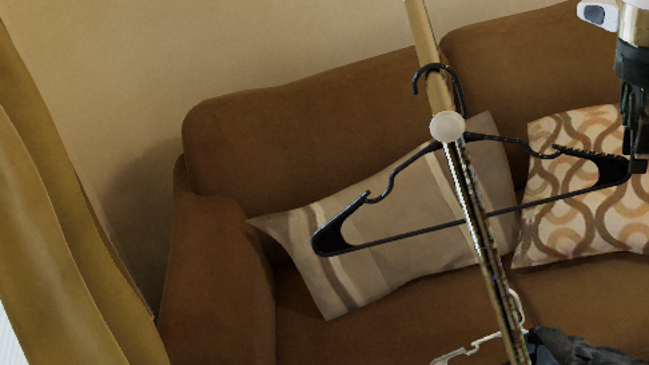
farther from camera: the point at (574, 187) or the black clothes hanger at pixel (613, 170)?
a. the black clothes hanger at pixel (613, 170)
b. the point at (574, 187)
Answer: b. the point at (574, 187)
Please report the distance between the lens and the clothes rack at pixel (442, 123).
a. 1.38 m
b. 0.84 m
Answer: a. 1.38 m
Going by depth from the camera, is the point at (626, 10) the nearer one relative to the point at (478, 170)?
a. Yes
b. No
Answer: a. Yes
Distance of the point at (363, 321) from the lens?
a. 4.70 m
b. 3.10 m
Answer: b. 3.10 m
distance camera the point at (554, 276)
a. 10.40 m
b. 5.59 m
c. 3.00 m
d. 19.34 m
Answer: c. 3.00 m
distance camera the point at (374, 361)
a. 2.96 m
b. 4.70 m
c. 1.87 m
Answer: a. 2.96 m
